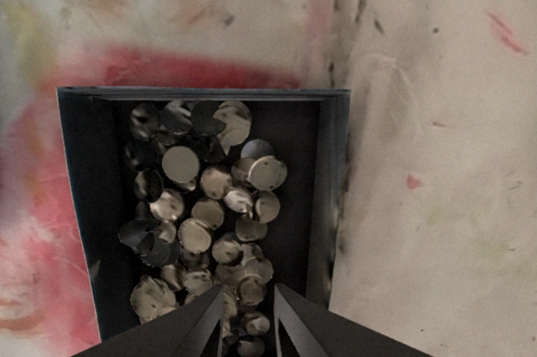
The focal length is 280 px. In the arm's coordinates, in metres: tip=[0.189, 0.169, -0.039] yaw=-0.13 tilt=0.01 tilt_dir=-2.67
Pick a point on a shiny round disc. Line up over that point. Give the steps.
Shiny round disc: at (254, 284)
Going straight down, the gripper lands at: (249, 290)
Gap right in the picture ≈ 0.003 m
Gap up in the picture ≈ 0.002 m
Picture right, in the arm's axes = (cos(yaw), sin(yaw)) = (cos(-0.13), sin(-0.13)) = (0.992, -0.130)
Picture up, in the arm's axes = (-sin(yaw), cos(yaw)) = (0.130, 0.992)
Move = gap right × picture right + gap up × picture up = 0.003 × (0.992, -0.130) + 0.002 × (0.130, 0.992) = (0.003, 0.002) m
New position = tip + move = (0.189, 0.169) + (0.003, 0.002) = (0.192, 0.171) m
Distance to move = √(0.003² + 0.002²) = 0.004 m
Lined up to begin with (within 0.02 m)? 0.004 < 0.02, so yes
